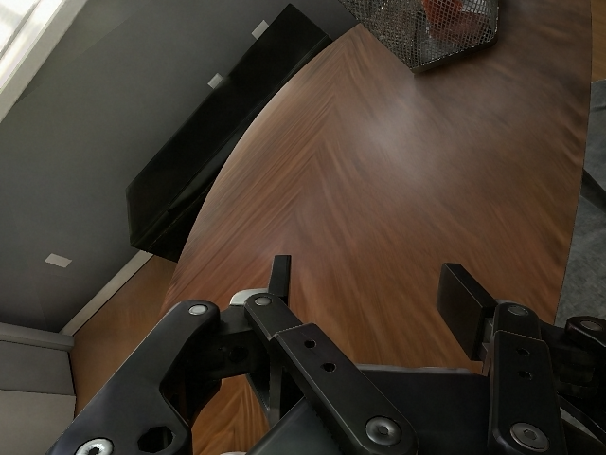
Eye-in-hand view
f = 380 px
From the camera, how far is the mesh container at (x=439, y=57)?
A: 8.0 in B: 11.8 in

B

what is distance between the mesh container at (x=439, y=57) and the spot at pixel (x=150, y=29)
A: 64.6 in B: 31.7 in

A

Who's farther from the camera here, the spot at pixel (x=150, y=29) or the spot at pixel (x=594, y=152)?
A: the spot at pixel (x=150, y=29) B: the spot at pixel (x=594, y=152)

A

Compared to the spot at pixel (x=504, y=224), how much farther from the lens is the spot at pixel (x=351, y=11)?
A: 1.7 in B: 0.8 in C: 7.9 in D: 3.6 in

A

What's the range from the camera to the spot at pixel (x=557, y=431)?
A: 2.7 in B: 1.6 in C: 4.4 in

A

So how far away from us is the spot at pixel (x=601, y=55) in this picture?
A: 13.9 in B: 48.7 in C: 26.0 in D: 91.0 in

B

